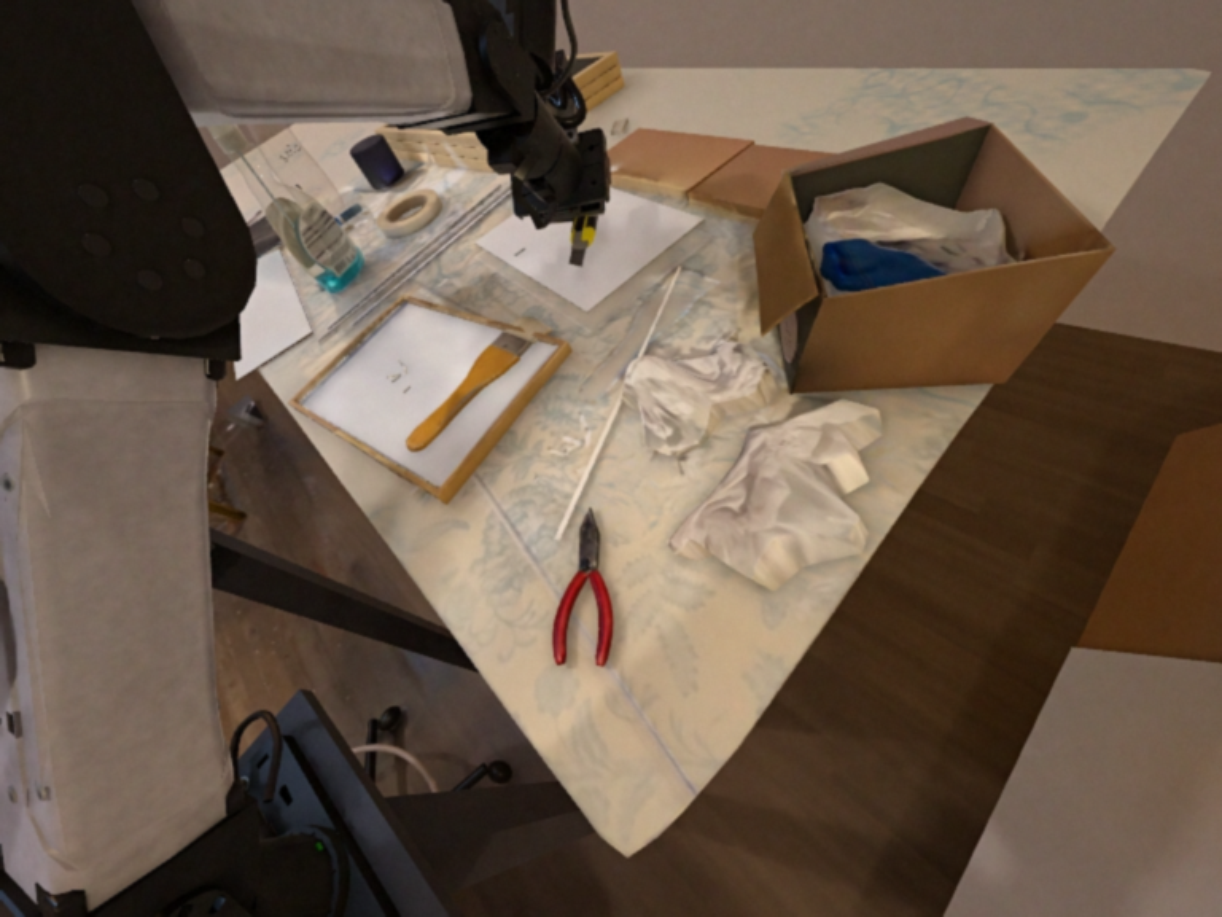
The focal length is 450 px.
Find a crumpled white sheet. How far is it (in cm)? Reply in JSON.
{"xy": [778, 487], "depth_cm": 31.6}
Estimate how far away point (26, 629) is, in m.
0.146
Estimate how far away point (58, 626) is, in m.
0.149
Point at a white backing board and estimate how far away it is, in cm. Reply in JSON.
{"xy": [444, 352], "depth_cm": 54.9}
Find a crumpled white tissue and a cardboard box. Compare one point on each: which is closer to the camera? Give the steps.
Crumpled white tissue: pixel (686, 386), depth ≈ 39.5 cm
Cardboard box: pixel (925, 331), depth ≈ 31.9 cm
Depths: 31.9 < 39.5
Closer: cardboard box
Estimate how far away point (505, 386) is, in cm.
48.6
